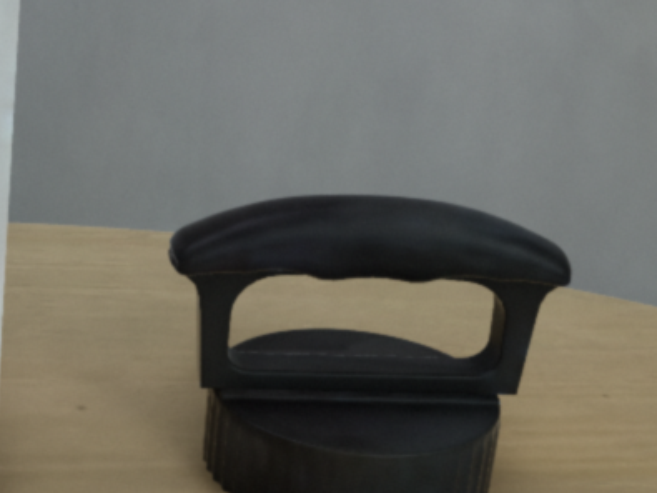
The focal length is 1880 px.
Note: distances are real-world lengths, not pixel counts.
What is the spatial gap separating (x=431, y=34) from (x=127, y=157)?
0.330m

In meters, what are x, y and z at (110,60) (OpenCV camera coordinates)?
(-0.130, -0.111, 1.119)

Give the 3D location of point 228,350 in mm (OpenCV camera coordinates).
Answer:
(-23, 24, 429)

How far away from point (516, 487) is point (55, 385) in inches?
4.60

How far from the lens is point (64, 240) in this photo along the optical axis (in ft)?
1.837

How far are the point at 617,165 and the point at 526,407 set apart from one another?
26.4cm

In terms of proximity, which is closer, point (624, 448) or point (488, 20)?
point (624, 448)

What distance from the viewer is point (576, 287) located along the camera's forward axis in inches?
30.07

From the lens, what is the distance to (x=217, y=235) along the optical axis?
410mm

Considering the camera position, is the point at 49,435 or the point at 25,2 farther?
the point at 25,2

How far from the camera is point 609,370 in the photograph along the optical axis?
0.515 meters

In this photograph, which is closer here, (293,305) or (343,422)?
(343,422)

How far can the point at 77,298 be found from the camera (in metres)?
0.520

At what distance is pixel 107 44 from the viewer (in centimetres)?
112.0

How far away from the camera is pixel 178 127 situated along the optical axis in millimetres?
1052

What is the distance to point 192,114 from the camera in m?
1.036

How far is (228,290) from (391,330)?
11.6 centimetres

